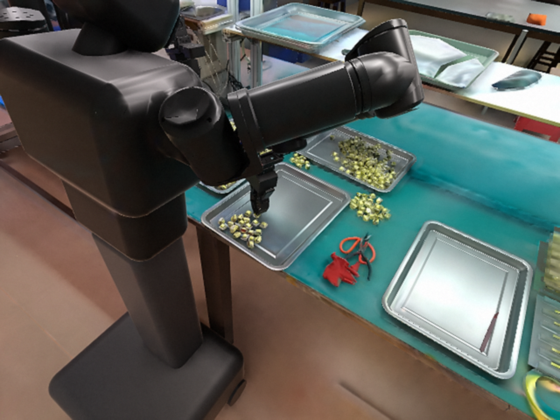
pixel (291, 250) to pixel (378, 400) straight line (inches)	33
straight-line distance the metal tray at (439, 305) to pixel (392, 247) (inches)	7
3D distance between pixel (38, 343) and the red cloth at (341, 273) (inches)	52
